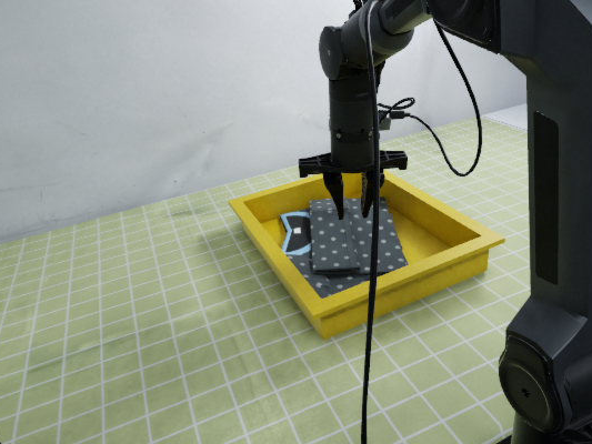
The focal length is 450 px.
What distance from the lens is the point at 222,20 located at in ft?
3.034

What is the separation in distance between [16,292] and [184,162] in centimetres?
41.1

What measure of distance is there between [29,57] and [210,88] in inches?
12.88

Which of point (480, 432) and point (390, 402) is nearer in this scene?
point (480, 432)

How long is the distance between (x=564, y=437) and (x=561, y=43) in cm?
27.0

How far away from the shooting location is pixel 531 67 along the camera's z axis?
26.2 centimetres

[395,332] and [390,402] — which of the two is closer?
[390,402]

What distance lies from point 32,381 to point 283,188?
0.496 meters

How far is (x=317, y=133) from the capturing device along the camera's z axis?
111.5cm

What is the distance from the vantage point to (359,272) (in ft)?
2.236

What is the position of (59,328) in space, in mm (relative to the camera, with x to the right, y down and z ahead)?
(-348, 156, 680)

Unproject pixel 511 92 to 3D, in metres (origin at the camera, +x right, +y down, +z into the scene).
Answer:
(0.635, -0.381, 1.311)

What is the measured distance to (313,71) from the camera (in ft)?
3.429

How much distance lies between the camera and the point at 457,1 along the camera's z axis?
27.5 centimetres

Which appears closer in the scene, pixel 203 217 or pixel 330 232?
pixel 330 232

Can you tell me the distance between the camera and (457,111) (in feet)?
4.132

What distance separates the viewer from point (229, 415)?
50.7 centimetres
